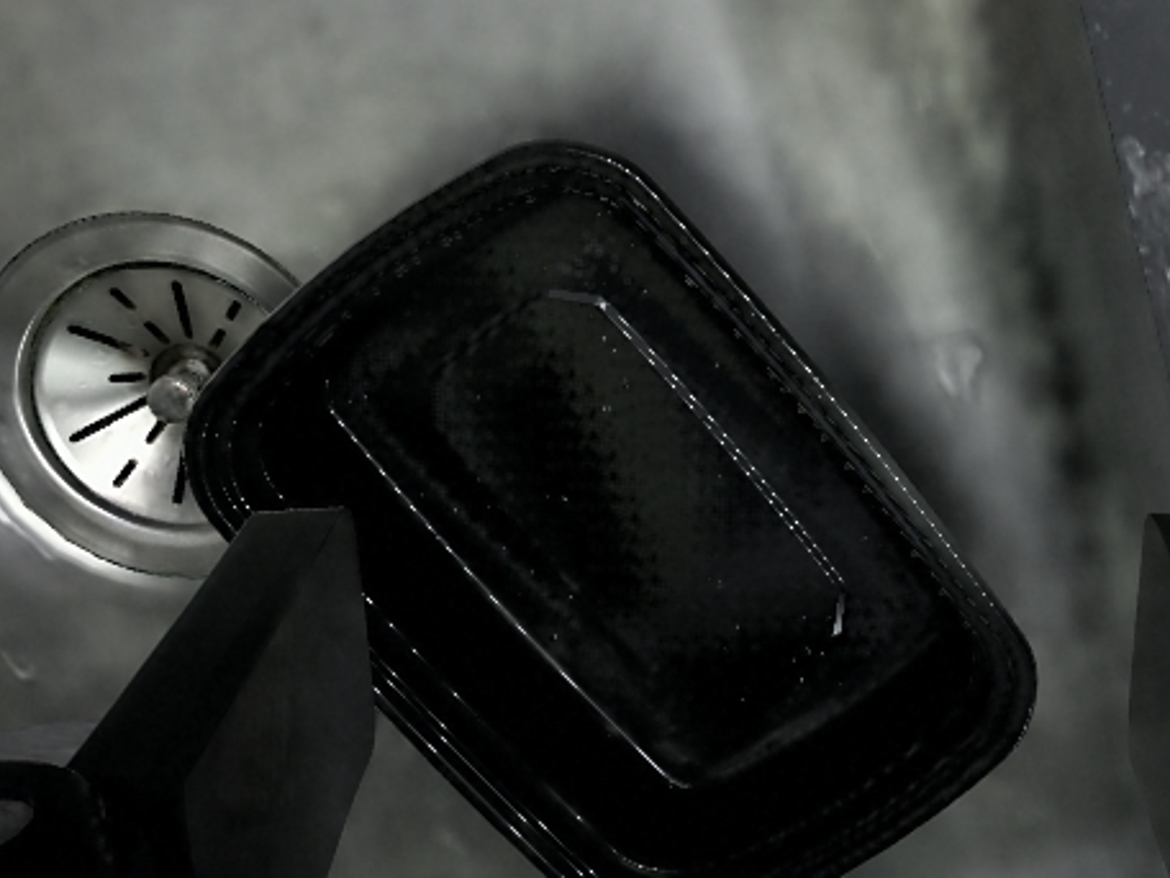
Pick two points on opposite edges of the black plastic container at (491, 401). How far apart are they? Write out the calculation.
True size ~ 22.4 cm
Edge pixels: (343, 252), (878, 854)
Apparent size = sqrt((878 - 343)**2 + (854 - 252)**2) = 805 px
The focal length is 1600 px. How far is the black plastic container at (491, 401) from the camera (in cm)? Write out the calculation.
Depth = focal length * true size / apparent size = 1600 * 22.4 / 805 = 44.5 cm
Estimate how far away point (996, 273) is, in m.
0.444
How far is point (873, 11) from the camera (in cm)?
42.2
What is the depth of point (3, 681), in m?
0.498
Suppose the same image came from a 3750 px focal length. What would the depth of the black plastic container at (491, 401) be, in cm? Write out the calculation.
Depth = focal length * true size / apparent size = 3750 * 22.4 / 805 = 104.3 cm
